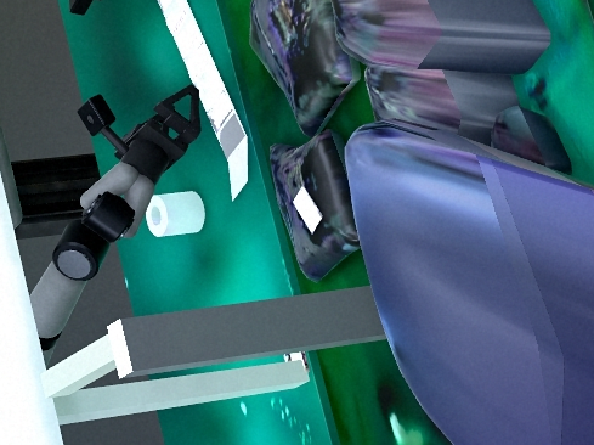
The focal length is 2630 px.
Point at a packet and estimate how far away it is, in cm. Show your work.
Position in the image: (317, 259)
Edges: (305, 143), (328, 272)
Apparent size = sqrt((328 - 305)^2 + (272 - 143)^2) = 131 px
True size: about 16.9 cm
Depth = focal length * true size / apparent size = 2630 * 16.9 / 131 = 339.3 cm
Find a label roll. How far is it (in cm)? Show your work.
Position in the image: (170, 218)
Edges: (145, 217), (203, 210)
Apparent size = sqrt((203 - 145)^2 + (217 - 210)^2) = 58 px
True size: about 8.2 cm
Depth = focal length * true size / apparent size = 2630 * 8.2 / 58 = 371.8 cm
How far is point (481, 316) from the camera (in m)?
2.860
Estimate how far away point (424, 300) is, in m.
2.918
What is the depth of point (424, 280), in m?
2.915
